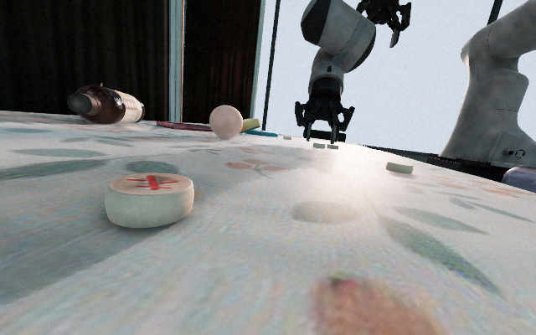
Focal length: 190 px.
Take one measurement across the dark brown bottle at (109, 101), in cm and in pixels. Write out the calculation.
Real size ≈ 5.8 cm
Endpoints: (109, 88), (111, 124)
Apparent size = √((111 − 109)² + (124 − 88)²) = 36 px
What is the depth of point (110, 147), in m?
0.16
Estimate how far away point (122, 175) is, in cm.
9.7
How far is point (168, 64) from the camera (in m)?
0.71
